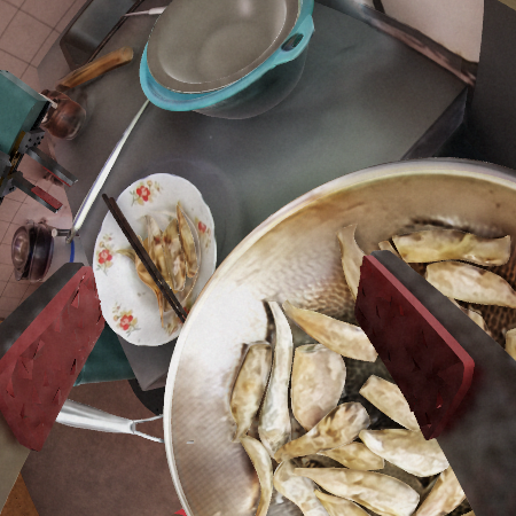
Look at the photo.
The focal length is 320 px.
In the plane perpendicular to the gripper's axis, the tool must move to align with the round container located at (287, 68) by 0.059 m right and 0.099 m up.
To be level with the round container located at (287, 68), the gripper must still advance 0.253 m.
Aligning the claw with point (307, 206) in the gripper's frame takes 0.053 m right and 0.012 m down.
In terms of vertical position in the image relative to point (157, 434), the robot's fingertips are further up.
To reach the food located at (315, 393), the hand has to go right.
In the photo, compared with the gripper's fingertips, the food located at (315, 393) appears lower.
